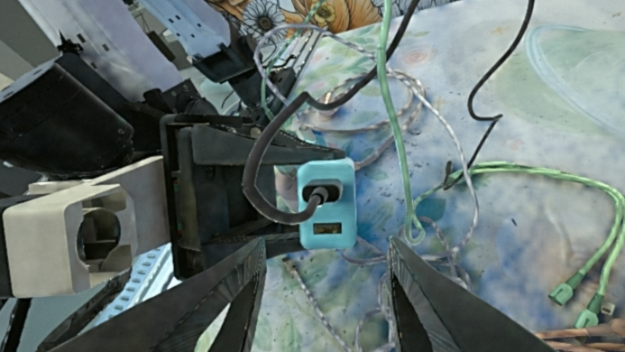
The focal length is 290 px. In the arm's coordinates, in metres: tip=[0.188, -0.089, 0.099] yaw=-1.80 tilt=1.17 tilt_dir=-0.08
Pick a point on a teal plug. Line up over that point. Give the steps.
Teal plug: pixel (337, 217)
Where the gripper would land: (401, 337)
Offset right in the image ≈ 0.006 m, ignoring height (the point only appears left of the landing spot because of the viewpoint)
Offset up in the image ≈ 0.016 m
Image right, in the arm's axes = (cos(yaw), sin(yaw)) = (cos(-1.80), sin(-1.80)) = (-0.227, -0.974)
Image up, in the arm's axes = (-sin(yaw), cos(yaw)) = (0.974, -0.227)
Move = offset right × image right + offset up × image up = 0.006 × (-0.227, -0.974) + 0.016 × (0.974, -0.227) = (0.014, -0.009) m
Goal = tip + move = (0.188, -0.089) + (0.014, -0.009) = (0.202, -0.098) m
Length of the move = √(0.014² + (-0.009)²) = 0.017 m
Lined up already (within 0.02 m)? 0.017 < 0.02, so yes
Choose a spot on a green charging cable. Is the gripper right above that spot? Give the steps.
Green charging cable: pixel (407, 190)
Where the gripper would land: (401, 337)
Offset right in the image ≈ 0.037 m
Offset up in the image ≈ 0.035 m
Image right, in the arm's axes = (cos(yaw), sin(yaw)) = (cos(-1.80), sin(-1.80)) = (-0.227, -0.974)
Image up, in the arm's axes = (-sin(yaw), cos(yaw)) = (0.974, -0.227)
Move = offset right × image right + offset up × image up = 0.037 × (-0.227, -0.974) + 0.035 × (0.974, -0.227) = (0.026, -0.044) m
Goal = tip + move = (0.188, -0.089) + (0.026, -0.044) = (0.214, -0.133) m
Length of the move = √(0.026² + (-0.044)²) = 0.051 m
Lined up (within 0.02 m)? 0.051 ≥ 0.02, so no
